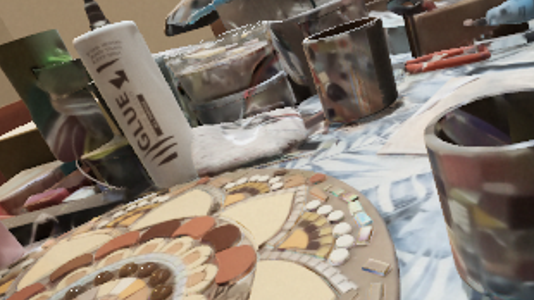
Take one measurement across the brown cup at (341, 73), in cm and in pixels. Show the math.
Physical size ≈ 10.7 cm
Edge pixels: (315, 82), (390, 59)
Size in the image = √((390 - 315)² + (82 - 59)²) = 78 px
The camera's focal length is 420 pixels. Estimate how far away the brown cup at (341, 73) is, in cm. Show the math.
Distance = focal length · physical size / size in the image = 420 · 10.7 / 78 = 57.6 cm
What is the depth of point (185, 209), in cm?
46.0
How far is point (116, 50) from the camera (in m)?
0.501
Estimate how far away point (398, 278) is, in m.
0.264
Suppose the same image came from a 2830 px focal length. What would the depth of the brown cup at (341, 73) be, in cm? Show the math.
Distance = focal length · physical size / size in the image = 2830 · 10.7 / 78 = 388.2 cm
